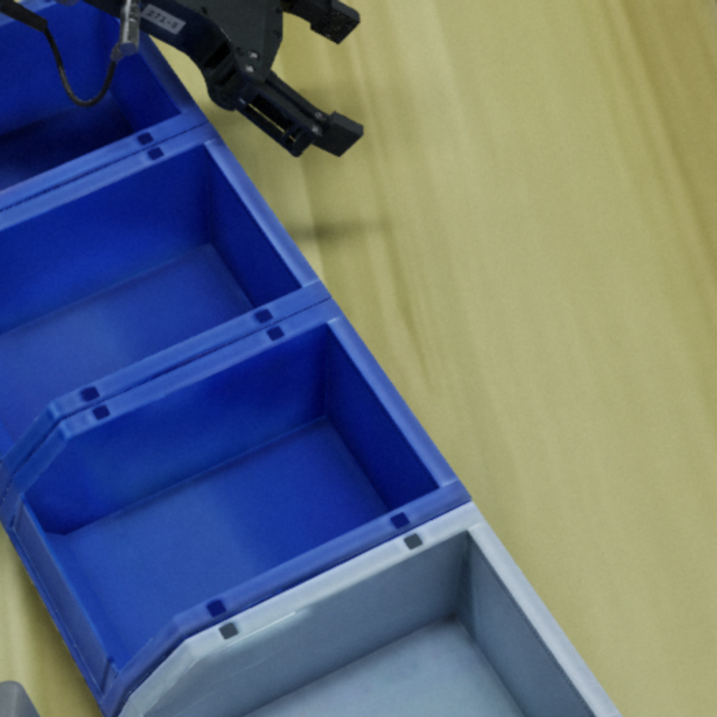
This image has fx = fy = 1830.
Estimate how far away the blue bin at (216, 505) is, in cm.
82.0
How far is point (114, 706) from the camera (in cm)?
78.7
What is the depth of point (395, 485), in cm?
84.2
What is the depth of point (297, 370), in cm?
85.4
